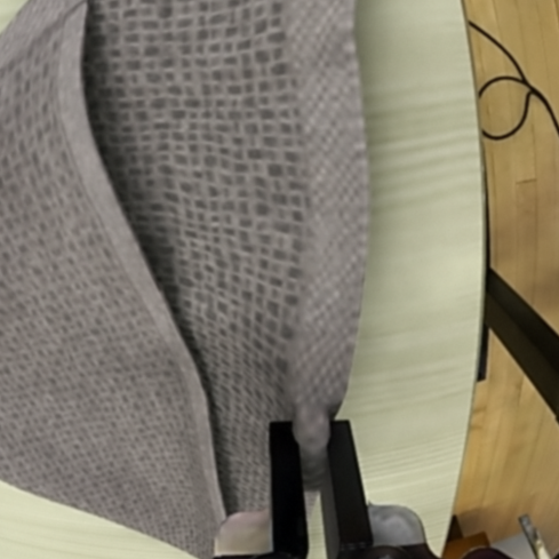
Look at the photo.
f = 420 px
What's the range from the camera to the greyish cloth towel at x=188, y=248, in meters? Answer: 0.122 m.
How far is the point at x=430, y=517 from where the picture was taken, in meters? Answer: 0.211 m.
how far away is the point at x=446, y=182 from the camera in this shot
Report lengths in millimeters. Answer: 124 mm.
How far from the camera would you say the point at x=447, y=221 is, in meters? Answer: 0.130 m.
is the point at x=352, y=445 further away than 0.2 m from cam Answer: No.
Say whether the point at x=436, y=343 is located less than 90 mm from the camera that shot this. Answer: No.
